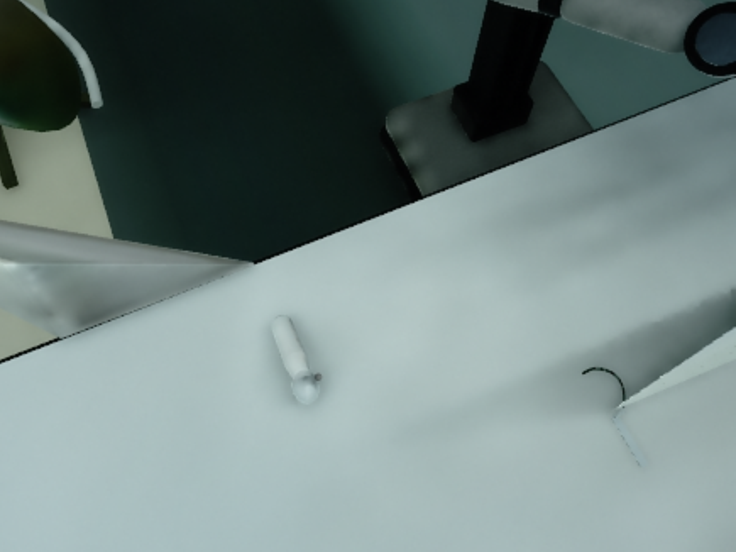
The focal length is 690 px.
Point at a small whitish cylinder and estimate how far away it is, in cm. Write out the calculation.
Location: (281, 332)
Edges: (283, 315), (313, 400)
Span in the image = √((313 - 283)² + (400 - 315)²) = 90 px
Real span ≈ 12.4 cm
Depth = focal length · real span / span in the image = 690 · 12.4 / 90 = 95.1 cm
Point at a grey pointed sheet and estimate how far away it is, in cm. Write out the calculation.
Location: (95, 268)
Edges: (45, 330), (62, 230)
Span in the image = √((62 - 45)² + (330 - 230)²) = 101 px
Real span ≈ 14.1 cm
Depth = focal length · real span / span in the image = 690 · 14.1 / 101 = 96.3 cm
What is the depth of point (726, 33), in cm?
60.6
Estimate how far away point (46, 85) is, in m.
1.620
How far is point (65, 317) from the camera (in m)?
0.944
